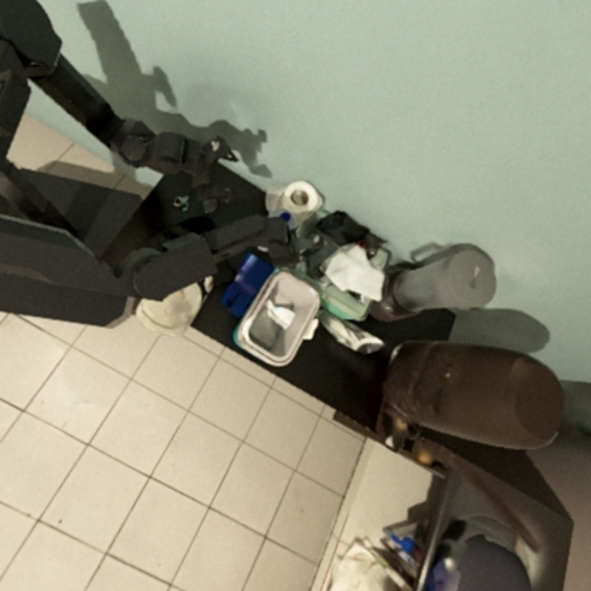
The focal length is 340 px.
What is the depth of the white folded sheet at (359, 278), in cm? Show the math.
True size ≈ 19.1 cm
Edge pixels: (338, 253), (377, 300)
Apparent size = √((377 - 338)² + (300 - 253)²) = 61 px
Depth = focal length · true size / apparent size = 340 · 19.1 / 61 = 106.5 cm
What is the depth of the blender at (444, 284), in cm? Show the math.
True size ≈ 13.0 cm
Edge pixels: (443, 259), (446, 307)
Apparent size = √((446 - 443)² + (307 - 259)²) = 48 px
Depth = focal length · true size / apparent size = 340 · 13.0 / 48 = 92.1 cm
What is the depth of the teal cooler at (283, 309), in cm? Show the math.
True size ≈ 25.2 cm
Edge pixels: (256, 355), (301, 280)
Apparent size = √((301 - 256)² + (355 - 280)²) = 87 px
Depth = focal length · true size / apparent size = 340 · 25.2 / 87 = 98.5 cm
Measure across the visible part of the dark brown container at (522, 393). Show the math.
True size ≈ 26.0 cm
Edge pixels: (462, 437), (486, 344)
Apparent size = √((486 - 462)² + (437 - 344)²) = 96 px
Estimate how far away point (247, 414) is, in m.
1.73
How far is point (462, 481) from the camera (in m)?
1.08
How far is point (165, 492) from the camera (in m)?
1.56
